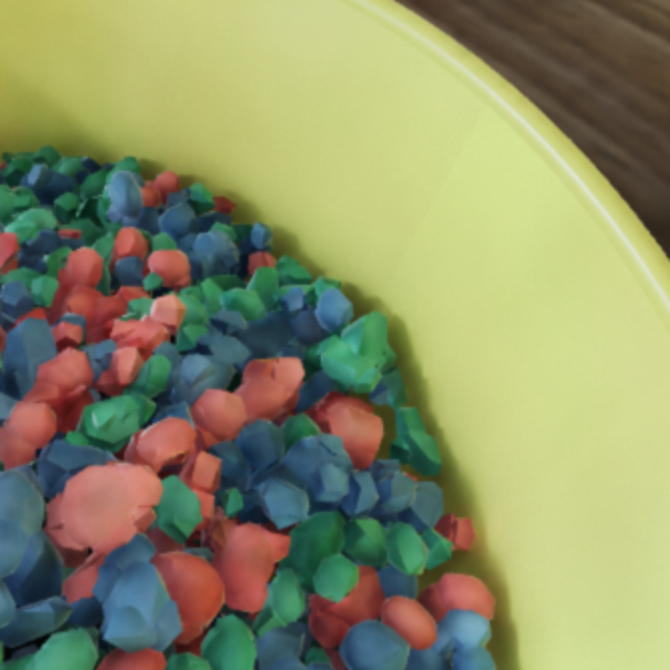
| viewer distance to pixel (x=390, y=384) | 11.1 cm. |
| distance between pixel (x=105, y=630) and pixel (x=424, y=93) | 6.3 cm. |
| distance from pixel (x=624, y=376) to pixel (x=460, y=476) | 2.8 cm. |
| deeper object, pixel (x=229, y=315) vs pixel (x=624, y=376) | Pixel (x=229, y=315). |
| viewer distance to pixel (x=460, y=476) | 10.8 cm. |
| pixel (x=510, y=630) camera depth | 10.0 cm. |
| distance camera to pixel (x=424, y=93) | 9.8 cm. |
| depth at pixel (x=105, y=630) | 8.5 cm. |
